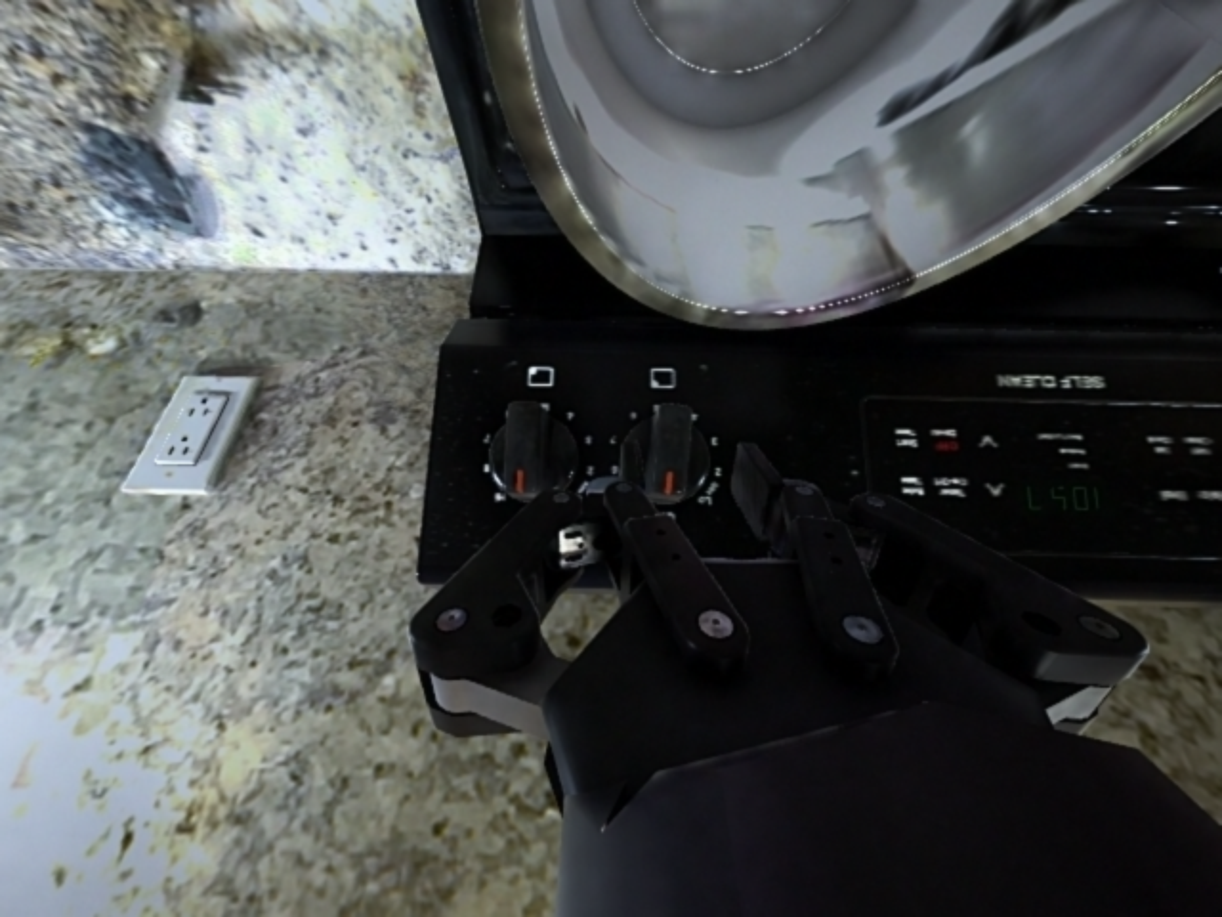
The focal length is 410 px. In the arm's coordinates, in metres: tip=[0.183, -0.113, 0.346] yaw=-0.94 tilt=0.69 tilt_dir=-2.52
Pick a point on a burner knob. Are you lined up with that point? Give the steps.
Burner knob: pixel (539, 442)
Where the gripper would land if lowered vertically: (661, 127)
Gap right in the picture ≈ -0.066 m
Gap up in the picture ≈ -0.027 m
Picture right, in the arm's axes = (cos(yaw), sin(yaw)) = (cos(-0.94), sin(-0.94)) = (0.590, -0.808)
Picture up, in the arm's axes = (-sin(yaw), cos(yaw)) = (0.808, 0.590)
Move = gap right × picture right + gap up × picture up = -0.066 × (0.590, -0.808) + (-0.027) × (0.808, 0.590) = (-0.061, 0.037) m
Goal = tip + move = (0.183, -0.113) + (-0.061, 0.037) = (0.122, -0.076) m
Length of the move = √((-0.061)² + 0.037²) = 0.071 m
Lined up (within 0.02 m)? 0.071 ≥ 0.02, so no
